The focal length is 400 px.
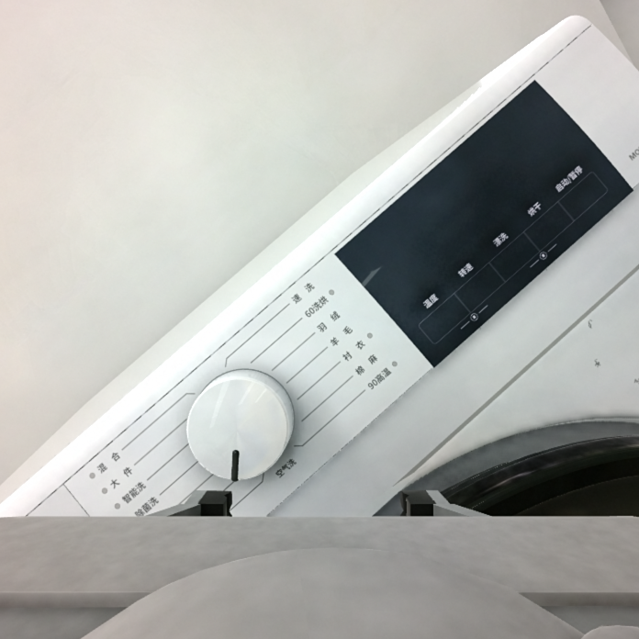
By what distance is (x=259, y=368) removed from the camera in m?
0.22

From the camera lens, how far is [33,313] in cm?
69.5

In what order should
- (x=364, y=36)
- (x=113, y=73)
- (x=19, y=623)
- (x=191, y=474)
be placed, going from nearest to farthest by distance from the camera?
(x=19, y=623) < (x=191, y=474) < (x=113, y=73) < (x=364, y=36)

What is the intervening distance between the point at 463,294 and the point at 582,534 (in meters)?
0.14

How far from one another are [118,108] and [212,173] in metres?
0.18

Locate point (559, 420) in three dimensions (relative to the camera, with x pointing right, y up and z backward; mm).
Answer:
(143, -61, -246)

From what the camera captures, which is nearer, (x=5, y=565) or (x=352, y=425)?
(x=5, y=565)

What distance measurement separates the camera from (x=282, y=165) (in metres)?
0.75

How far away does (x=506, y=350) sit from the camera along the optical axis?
234mm

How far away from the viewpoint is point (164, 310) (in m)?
0.74

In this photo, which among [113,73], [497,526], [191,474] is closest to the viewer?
[497,526]

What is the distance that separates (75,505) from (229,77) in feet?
2.37

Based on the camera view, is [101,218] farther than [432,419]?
Yes

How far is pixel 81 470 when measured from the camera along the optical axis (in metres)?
0.22

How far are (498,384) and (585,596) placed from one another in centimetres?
16.3

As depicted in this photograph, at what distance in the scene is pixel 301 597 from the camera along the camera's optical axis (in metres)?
0.04

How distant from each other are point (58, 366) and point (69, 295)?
0.432 feet

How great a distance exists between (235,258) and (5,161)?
401mm

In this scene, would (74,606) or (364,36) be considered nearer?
(74,606)

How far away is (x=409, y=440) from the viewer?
0.23m

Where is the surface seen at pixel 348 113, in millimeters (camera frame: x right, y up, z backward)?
(54, 387, -760)

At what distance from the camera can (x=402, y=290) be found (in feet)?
0.74

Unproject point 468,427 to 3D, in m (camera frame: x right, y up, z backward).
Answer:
(0.085, -0.062, -0.235)
